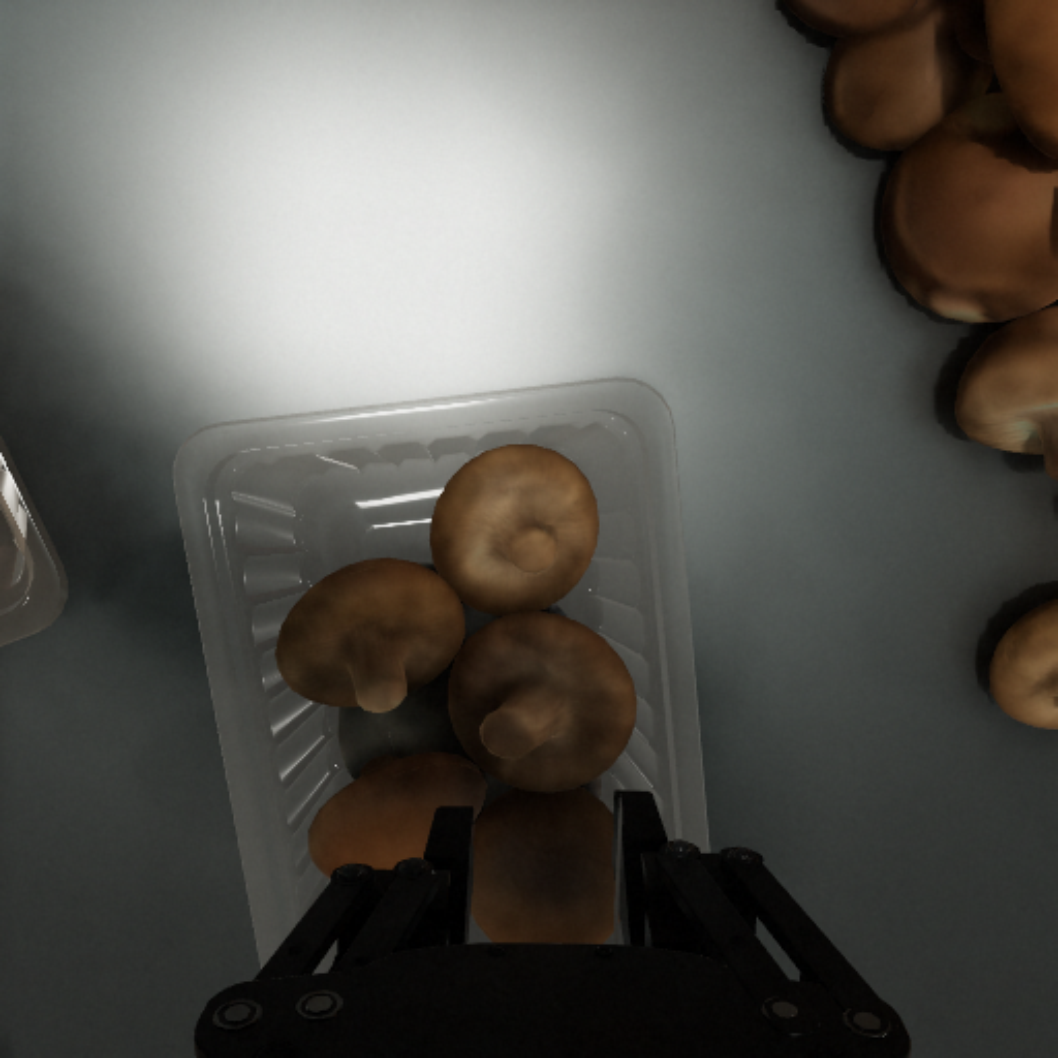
What does the brown mushroom at (567, 687) measure across (centimetres)?
Looks like 4.9 cm.
So how far away from us is the brown mushroom at (567, 687) in this picture (centimetres)?
About 27.9 cm from the camera.
